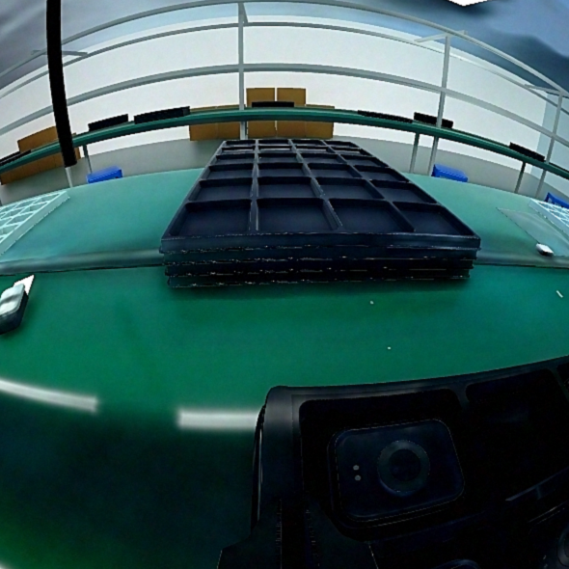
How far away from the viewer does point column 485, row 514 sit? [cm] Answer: 5.8 centimetres or so.
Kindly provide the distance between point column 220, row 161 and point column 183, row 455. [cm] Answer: My estimate is 42.7 centimetres.
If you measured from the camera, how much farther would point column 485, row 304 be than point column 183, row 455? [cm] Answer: Looks like 9.8 centimetres.
